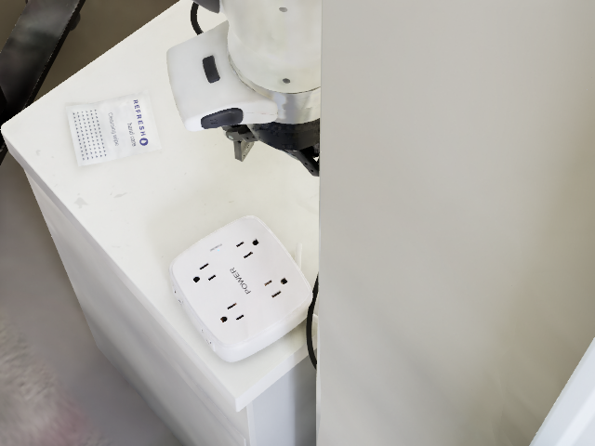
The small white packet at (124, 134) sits 125 centimetres from the camera.
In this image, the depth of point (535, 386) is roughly 66 centimetres.
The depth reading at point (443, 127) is 55 centimetres.
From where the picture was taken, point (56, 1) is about 195 centimetres away.
